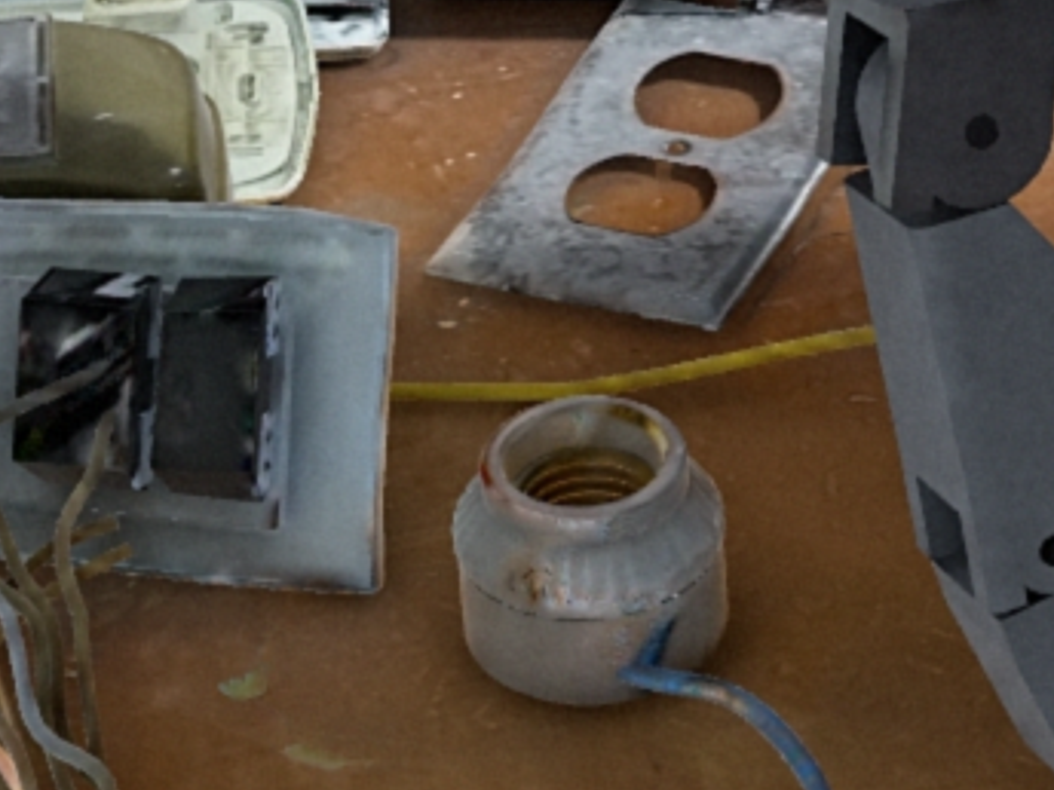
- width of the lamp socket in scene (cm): 5.1
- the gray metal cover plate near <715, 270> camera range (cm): 92.8
